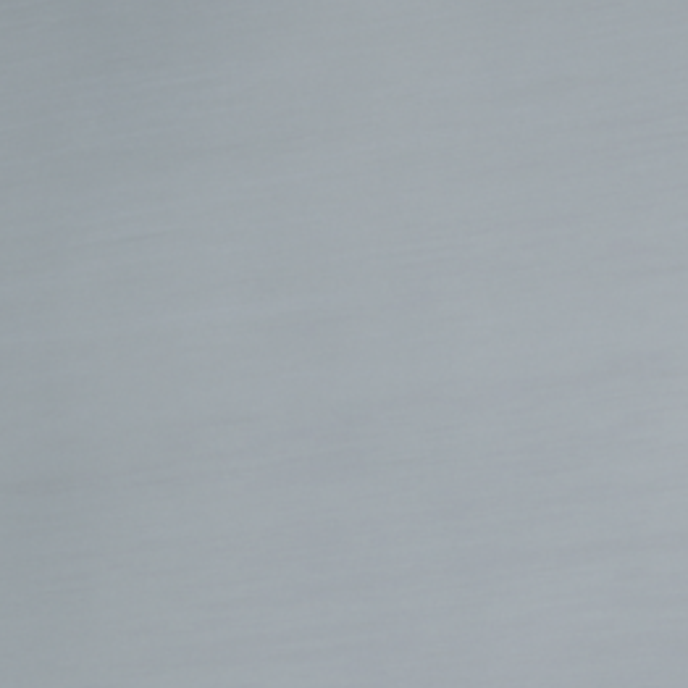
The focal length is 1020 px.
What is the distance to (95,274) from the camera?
14.18 inches

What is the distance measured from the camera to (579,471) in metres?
0.314

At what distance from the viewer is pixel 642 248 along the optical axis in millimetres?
337

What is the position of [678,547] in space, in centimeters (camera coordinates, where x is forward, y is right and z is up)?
(30.3, 9.8, -6.0)

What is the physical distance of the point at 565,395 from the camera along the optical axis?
32.3 cm

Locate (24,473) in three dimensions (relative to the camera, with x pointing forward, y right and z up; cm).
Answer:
(33.8, -10.8, -4.4)

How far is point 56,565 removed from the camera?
1.068 ft

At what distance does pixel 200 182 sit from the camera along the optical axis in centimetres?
36.7

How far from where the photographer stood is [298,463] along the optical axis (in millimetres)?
327

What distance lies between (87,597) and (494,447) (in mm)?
139

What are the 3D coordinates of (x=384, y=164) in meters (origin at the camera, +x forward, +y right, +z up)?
(0.359, 0.013, 0.058)

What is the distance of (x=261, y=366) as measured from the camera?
34.0 centimetres

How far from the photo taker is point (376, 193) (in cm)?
35.6
